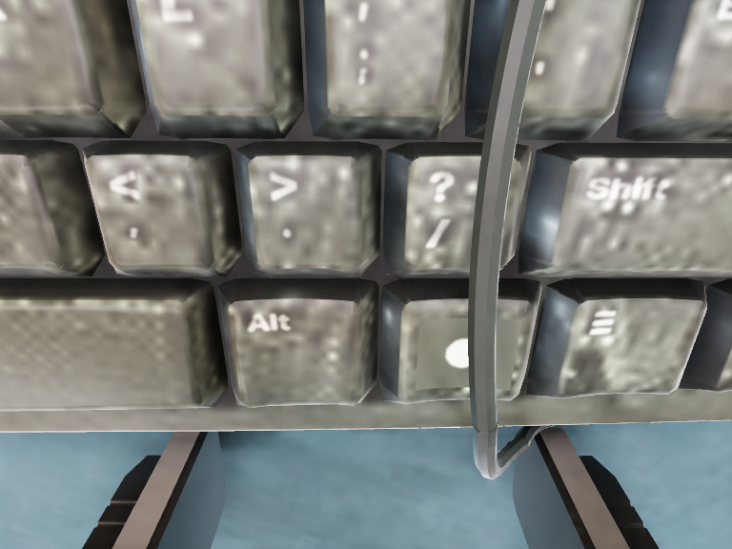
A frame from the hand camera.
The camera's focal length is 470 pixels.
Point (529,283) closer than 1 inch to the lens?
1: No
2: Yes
1
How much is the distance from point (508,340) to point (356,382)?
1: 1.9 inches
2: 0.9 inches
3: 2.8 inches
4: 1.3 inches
2
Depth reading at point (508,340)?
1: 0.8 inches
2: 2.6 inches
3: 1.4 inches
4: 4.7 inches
2
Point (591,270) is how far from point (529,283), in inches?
0.3 inches
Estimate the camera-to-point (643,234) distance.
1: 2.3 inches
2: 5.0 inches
1
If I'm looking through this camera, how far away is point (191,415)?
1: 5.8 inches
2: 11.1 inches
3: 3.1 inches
3
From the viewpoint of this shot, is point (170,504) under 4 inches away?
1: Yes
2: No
1
